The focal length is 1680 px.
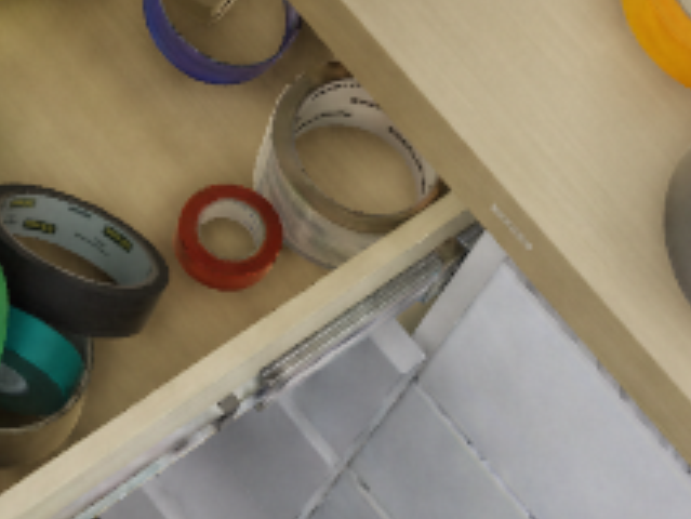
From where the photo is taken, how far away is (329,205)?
833 millimetres

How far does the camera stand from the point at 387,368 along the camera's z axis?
0.91m

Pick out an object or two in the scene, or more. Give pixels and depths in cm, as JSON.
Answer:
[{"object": "dark grey tape", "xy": [82, 231], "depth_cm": 83.1}]

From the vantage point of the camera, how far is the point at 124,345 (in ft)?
2.71

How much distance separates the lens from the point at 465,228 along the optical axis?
2.779ft

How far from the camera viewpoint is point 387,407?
958mm

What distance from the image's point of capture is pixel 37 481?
2.301 ft

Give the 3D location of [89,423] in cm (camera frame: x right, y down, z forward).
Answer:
(-12.3, 7.9, 80.4)

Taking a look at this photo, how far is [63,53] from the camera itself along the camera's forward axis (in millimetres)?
891

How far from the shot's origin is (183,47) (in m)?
0.88
